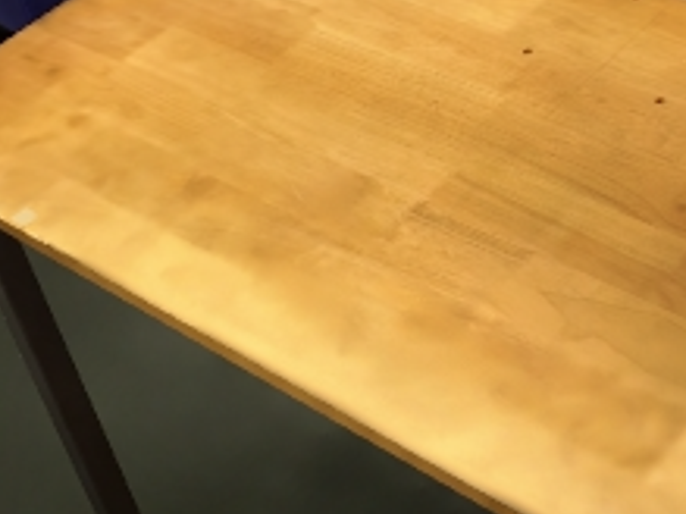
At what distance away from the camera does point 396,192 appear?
4.965ft

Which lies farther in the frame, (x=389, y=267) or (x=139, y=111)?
(x=139, y=111)

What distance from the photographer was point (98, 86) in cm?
173.1

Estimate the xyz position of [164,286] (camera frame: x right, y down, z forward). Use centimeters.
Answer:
(-15.5, 2.5, 148.4)

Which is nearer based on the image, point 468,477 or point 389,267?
point 468,477

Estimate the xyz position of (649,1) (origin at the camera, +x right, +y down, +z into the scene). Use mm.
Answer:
(309, -257, 1650)

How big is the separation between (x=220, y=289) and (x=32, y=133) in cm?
34.0

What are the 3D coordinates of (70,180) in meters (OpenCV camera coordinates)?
(-0.259, -0.074, 1.624)

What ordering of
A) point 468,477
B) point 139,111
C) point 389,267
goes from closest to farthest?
point 468,477, point 389,267, point 139,111

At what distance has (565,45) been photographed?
1624mm

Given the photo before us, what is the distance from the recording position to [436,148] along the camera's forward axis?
1.547 meters

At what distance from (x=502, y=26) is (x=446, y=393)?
1.609 ft

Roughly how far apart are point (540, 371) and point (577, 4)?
1.641 feet

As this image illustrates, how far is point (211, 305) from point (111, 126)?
302 mm

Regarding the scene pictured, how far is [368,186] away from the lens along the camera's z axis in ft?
5.012

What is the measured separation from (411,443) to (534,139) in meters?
0.365

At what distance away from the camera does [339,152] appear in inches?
61.92

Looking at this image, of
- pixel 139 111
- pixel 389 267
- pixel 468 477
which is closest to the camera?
pixel 468 477

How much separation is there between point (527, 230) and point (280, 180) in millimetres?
253

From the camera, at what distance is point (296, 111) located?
5.357ft

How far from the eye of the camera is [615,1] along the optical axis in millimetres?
1662

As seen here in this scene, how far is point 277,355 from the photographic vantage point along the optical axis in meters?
1.393

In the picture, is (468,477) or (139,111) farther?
(139,111)
